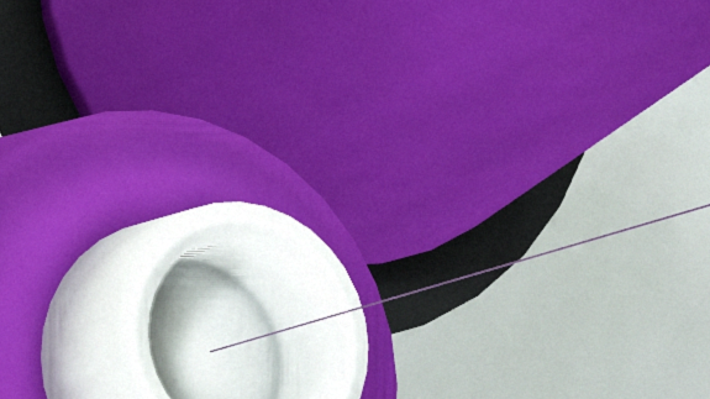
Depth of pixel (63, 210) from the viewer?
about 40.6 centimetres
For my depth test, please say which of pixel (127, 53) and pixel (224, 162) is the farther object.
pixel (127, 53)
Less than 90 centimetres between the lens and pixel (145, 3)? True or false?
true
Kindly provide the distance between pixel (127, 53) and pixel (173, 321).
about 11.3 centimetres
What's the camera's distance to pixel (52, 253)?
about 40.4 centimetres
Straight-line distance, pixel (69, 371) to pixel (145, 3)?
about 11.8 centimetres
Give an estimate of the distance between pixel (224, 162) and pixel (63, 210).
about 1.8 centimetres
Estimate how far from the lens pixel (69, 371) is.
about 39.7 centimetres
